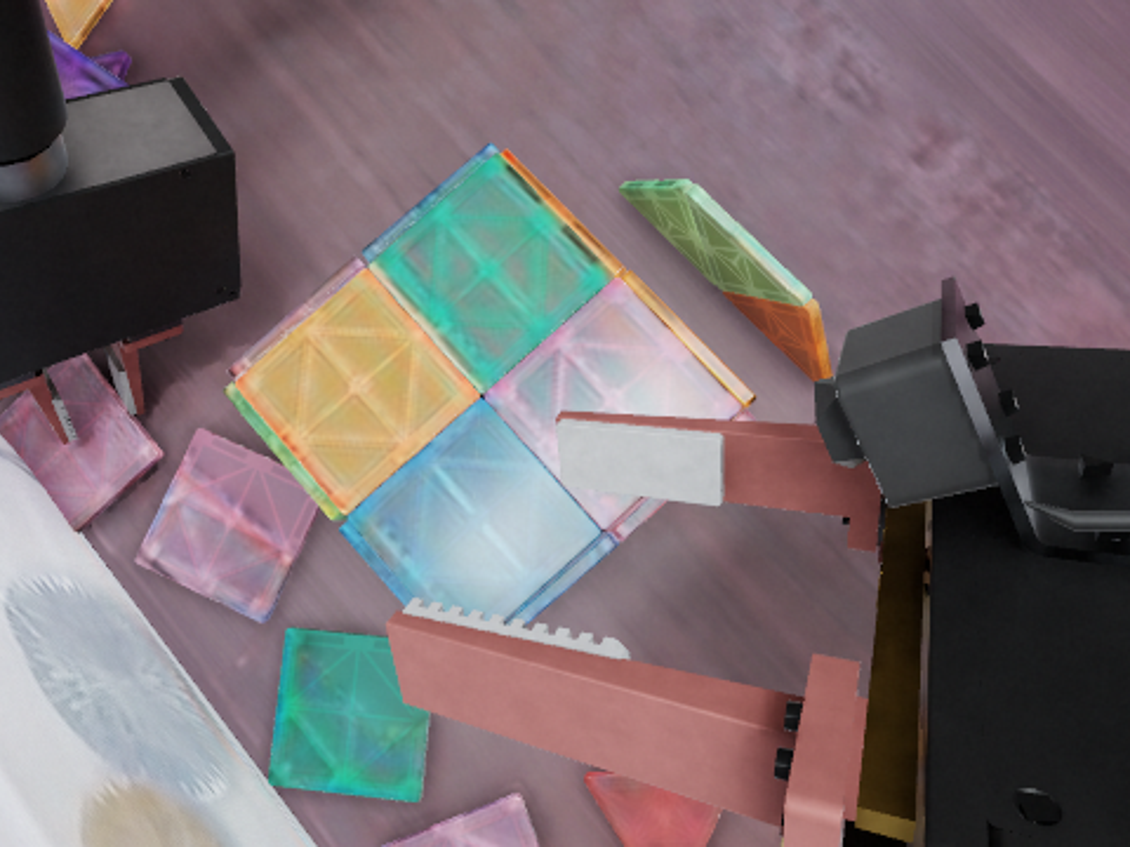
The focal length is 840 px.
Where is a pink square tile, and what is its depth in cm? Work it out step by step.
Position in the image: (203, 542)
Edges: (200, 593), (265, 456)
Span in pixels = √((265 - 200)² + (593 - 456)²) = 152 px
Real span ≈ 7.5 cm
Distance = focal length · real span / span in pixels = 840 · 7.5 / 152 = 41.4 cm
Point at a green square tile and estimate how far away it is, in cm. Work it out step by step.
Position in the image: (342, 709)
Edges: (344, 794), (362, 632)
Span in pixels = √((362 - 344)² + (794 - 632)²) = 163 px
Real span ≈ 7.6 cm
Distance = focal length · real span / span in pixels = 840 · 7.6 / 163 = 39.2 cm
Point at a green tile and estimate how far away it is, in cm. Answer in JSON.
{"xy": [672, 215], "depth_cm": 39.9}
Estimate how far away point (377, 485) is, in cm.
34.4
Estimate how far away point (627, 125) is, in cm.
43.9
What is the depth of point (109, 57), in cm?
45.6
